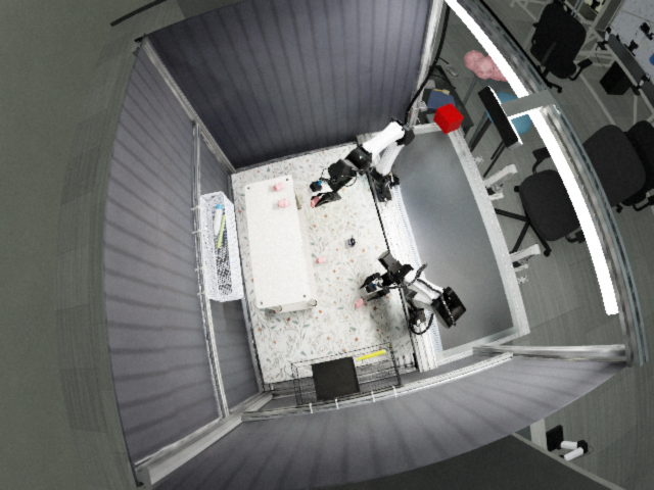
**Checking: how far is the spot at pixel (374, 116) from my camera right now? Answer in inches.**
Approx. 58.6 inches.

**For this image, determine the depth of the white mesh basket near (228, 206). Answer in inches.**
Approx. 44.5 inches.

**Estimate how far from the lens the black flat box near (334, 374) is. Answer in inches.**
Approx. 41.7 inches.

